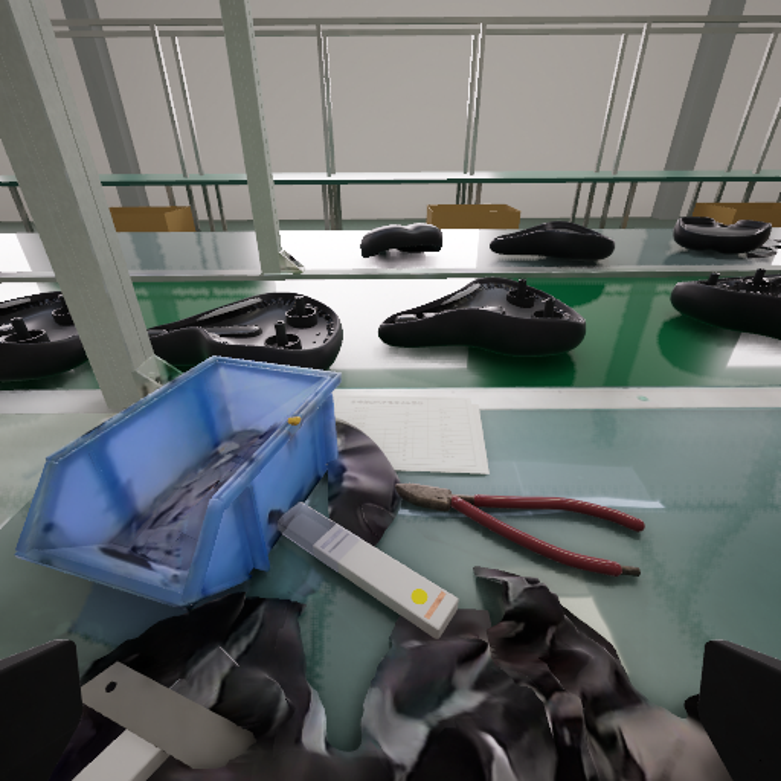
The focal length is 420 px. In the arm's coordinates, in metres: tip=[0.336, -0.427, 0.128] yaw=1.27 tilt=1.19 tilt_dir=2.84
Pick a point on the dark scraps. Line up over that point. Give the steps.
Dark scraps: pixel (595, 676)
Where the gripper would land: below the image
Error right in the image ≈ 0.093 m
Error up in the image ≈ 0.065 m
Image right, in the arm's axes = (cos(yaw), sin(yaw)) = (cos(1.27), sin(1.27)) = (0.296, 0.955)
Image up, in the arm's axes = (-sin(yaw), cos(yaw)) = (-0.955, 0.296)
Move = error right × image right + error up × image up = 0.093 × (0.296, 0.955) + 0.065 × (-0.955, 0.296) = (-0.035, 0.108) m
Target = tip + move = (0.336, -0.427) + (-0.035, 0.108) = (0.301, -0.319) m
Length of the move = √((-0.035)² + 0.108²) = 0.114 m
Lined up before moving (within 0.02 m)? 0.114 ≥ 0.02, so no
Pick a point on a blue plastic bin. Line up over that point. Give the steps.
Blue plastic bin: pixel (289, 435)
Where the gripper would land: below the image
Error right in the image ≈ -0.062 m
Error up in the image ≈ 0.172 m
Image right, in the arm's axes = (cos(yaw), sin(yaw)) = (cos(1.27), sin(1.27)) = (0.296, 0.955)
Image up, in the arm's axes = (-sin(yaw), cos(yaw)) = (-0.955, 0.296)
Move = error right × image right + error up × image up = -0.062 × (0.296, 0.955) + 0.172 × (-0.955, 0.296) = (-0.183, -0.008) m
Target = tip + move = (0.336, -0.427) + (-0.183, -0.008) = (0.153, -0.435) m
Length of the move = √((-0.183)² + (-0.008)²) = 0.183 m
Lined up before moving (within 0.02 m)? 0.183 ≥ 0.02, so no
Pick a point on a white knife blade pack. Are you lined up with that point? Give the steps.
White knife blade pack: pixel (411, 586)
Where the gripper would land: below the image
Error right in the image ≈ 0.011 m
Error up in the image ≈ 0.112 m
Image right, in the arm's axes = (cos(yaw), sin(yaw)) = (cos(1.27), sin(1.27)) = (0.296, 0.955)
Image up, in the arm's axes = (-sin(yaw), cos(yaw)) = (-0.955, 0.296)
Move = error right × image right + error up × image up = 0.011 × (0.296, 0.955) + 0.112 × (-0.955, 0.296) = (-0.104, 0.044) m
Target = tip + move = (0.336, -0.427) + (-0.104, 0.044) = (0.232, -0.383) m
Length of the move = √((-0.104)² + 0.044²) = 0.113 m
Lined up (within 0.02 m)? 0.113 ≥ 0.02, so no
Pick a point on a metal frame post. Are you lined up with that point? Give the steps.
Metal frame post: pixel (80, 208)
Where the gripper would land: below the image
Error right in the image ≈ -0.241 m
Error up in the image ≈ 0.320 m
Image right, in the arm's axes = (cos(yaw), sin(yaw)) = (cos(1.27), sin(1.27)) = (0.296, 0.955)
Image up, in the arm's axes = (-sin(yaw), cos(yaw)) = (-0.955, 0.296)
Move = error right × image right + error up × image up = -0.241 × (0.296, 0.955) + 0.320 × (-0.955, 0.296) = (-0.377, -0.135) m
Target = tip + move = (0.336, -0.427) + (-0.377, -0.135) = (-0.041, -0.562) m
Length of the move = √((-0.377)² + (-0.135)²) = 0.400 m
Lined up (within 0.02 m)? 0.400 ≥ 0.02, so no
